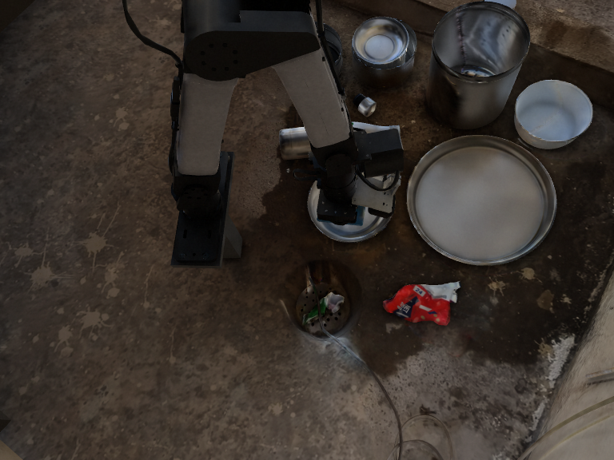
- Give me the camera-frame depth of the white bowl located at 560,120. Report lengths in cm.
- approx. 99.2 centimetres
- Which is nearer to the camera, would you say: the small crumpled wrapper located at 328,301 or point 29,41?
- the small crumpled wrapper located at 328,301
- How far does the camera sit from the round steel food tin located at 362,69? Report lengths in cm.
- approx. 103.6 centimetres
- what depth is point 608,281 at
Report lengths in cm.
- approx. 84.4 centimetres
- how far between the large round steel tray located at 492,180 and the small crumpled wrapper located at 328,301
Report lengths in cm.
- approx. 41.4 centimetres
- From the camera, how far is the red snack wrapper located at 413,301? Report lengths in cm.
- approx. 90.6 centimetres
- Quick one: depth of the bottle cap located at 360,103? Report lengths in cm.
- approx. 103.2 centimetres
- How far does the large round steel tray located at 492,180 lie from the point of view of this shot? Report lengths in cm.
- approx. 97.1 centimetres
